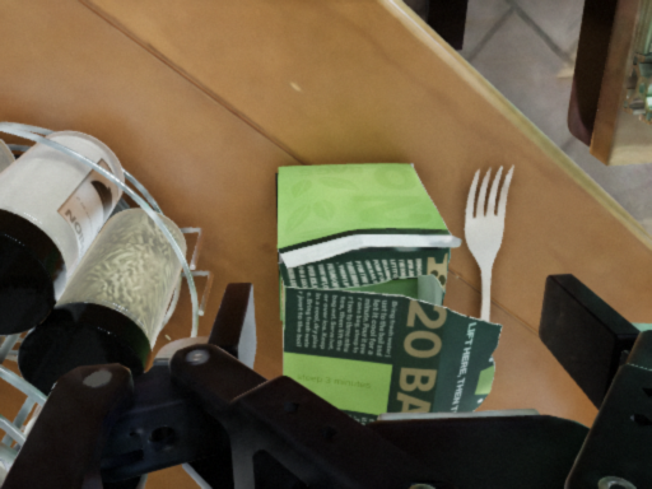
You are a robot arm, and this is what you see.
1. Estimate the distance between the camera and the green tea box seen at <372, 231>. Give it in mm. Digits only.
199
2. How far does the camera sit from the wire spice rack seen at <9, 127>? Give it in mm. Digits only.
209
3. How far is the wire spice rack seen at <9, 127> located from the fork seen at <488, 240>? Give it in mm. Digits only.
235
4. Estimate how far from the lens the fork seen at <488, 240> is. Give it in mm. Digits only.
296
5. Which of the spot at pixel <35, 257> and the spot at pixel <540, 383> is the camera farther from?
spot at pixel <540, 383>
